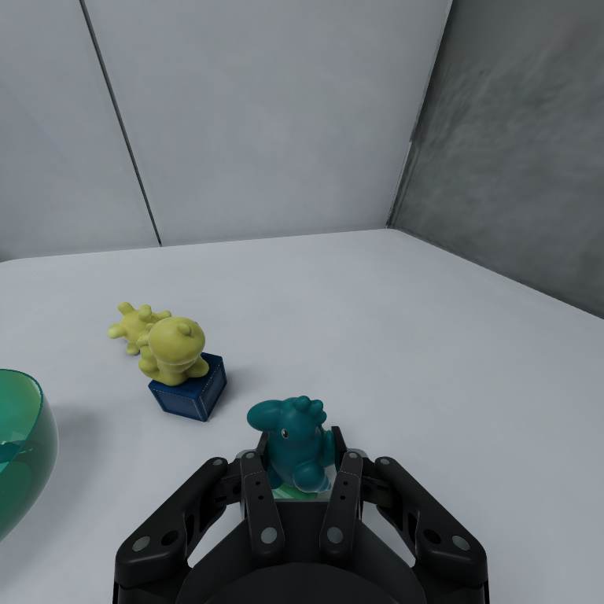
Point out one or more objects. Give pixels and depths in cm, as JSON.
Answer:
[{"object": "dark teal animal toy", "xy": [311, 448], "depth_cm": 14.9}, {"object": "dark blue block", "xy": [194, 406], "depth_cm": 22.4}, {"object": "yellow animal toy", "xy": [171, 344], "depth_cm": 17.0}]

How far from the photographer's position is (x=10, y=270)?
1.440 feet

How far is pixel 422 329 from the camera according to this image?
1.343 feet

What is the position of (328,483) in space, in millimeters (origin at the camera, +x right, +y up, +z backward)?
(19, -132, -153)

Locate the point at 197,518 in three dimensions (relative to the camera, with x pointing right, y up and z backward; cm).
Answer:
(-5.2, -10.8, -10.5)

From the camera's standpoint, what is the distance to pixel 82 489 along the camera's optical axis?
18.9cm

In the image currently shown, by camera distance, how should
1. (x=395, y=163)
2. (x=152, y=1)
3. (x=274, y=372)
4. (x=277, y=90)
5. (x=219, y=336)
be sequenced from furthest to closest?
(x=395, y=163), (x=277, y=90), (x=152, y=1), (x=219, y=336), (x=274, y=372)

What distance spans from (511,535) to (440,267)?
0.618 metres

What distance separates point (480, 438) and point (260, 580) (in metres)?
0.322

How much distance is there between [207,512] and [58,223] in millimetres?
679

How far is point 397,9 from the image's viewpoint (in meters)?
0.529

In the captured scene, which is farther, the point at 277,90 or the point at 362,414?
the point at 277,90

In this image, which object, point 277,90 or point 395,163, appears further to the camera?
point 395,163

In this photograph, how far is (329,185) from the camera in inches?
28.15

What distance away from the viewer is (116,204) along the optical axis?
50.1 centimetres

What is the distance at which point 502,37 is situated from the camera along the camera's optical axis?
55.4 cm

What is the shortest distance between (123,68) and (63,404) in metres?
0.583

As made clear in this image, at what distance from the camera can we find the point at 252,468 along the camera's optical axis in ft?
0.401
